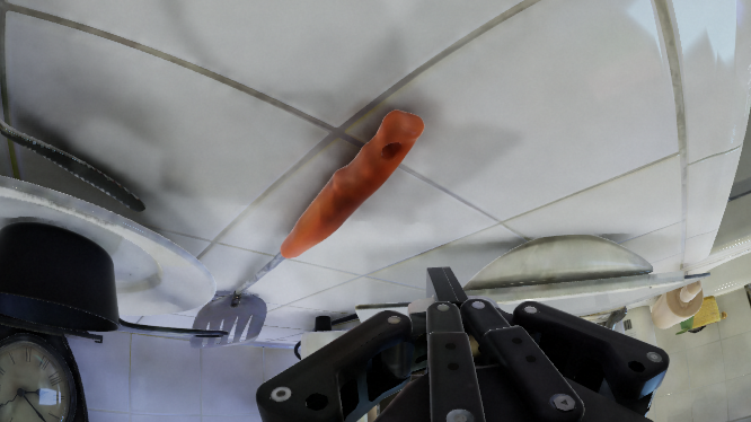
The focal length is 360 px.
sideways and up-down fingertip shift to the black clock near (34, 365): Left: 42.2 cm, down: 13.5 cm.
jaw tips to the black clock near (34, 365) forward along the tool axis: 6.0 cm.
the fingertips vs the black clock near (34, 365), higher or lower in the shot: Higher.
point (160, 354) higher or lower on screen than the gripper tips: Lower.
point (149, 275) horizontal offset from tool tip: Left: 17.2 cm.
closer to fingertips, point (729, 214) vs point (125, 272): Point (125, 272).
